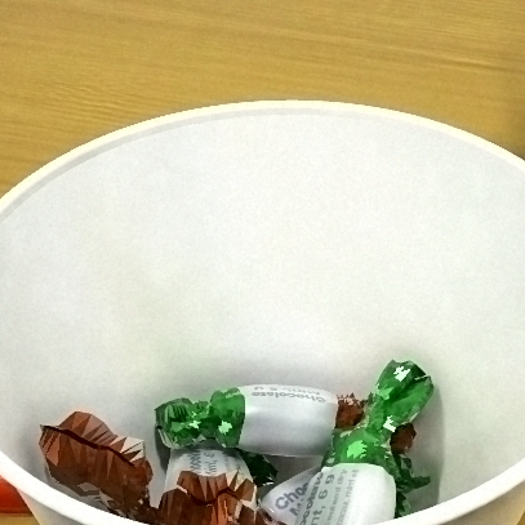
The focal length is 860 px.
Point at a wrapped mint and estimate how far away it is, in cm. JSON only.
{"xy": [265, 412], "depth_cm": 15.7}
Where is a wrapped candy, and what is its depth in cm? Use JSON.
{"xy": [356, 454], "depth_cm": 15.2}
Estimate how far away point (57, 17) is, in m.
0.42
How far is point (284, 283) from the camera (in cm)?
16.5
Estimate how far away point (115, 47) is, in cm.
39.4
